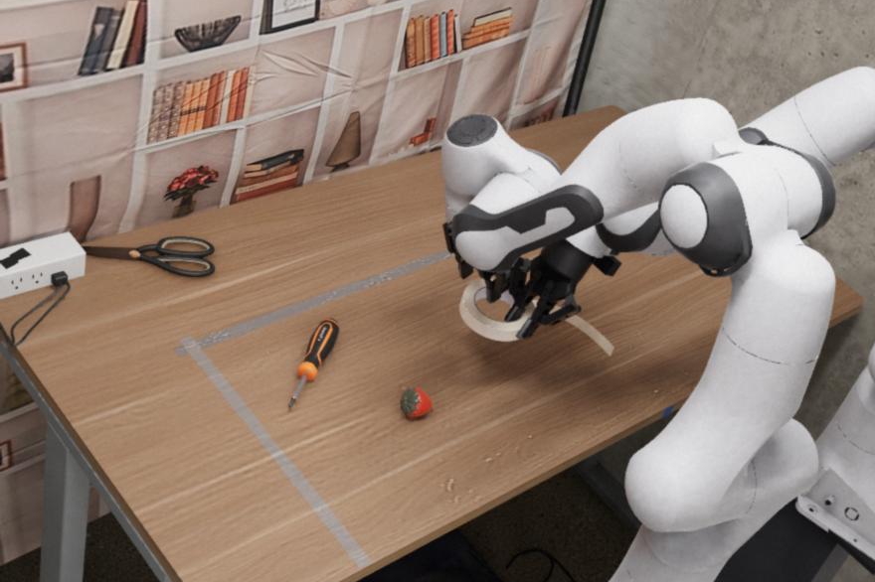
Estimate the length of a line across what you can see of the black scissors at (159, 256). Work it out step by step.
Physical span ≈ 16.9 cm
Endpoints: (95, 256), (204, 256)
Apparent span = 204 − 95 = 109 px
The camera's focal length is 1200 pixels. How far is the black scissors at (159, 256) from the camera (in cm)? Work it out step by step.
Depth = focal length × physical span / apparent span = 1200 × 16.9 / 109 = 186.1 cm
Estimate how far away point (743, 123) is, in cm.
250.8
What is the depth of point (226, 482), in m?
1.63
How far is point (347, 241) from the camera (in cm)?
210.1
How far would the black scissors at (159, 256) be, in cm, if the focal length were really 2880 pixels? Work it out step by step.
Depth = focal length × physical span / apparent span = 2880 × 16.9 / 109 = 446.5 cm
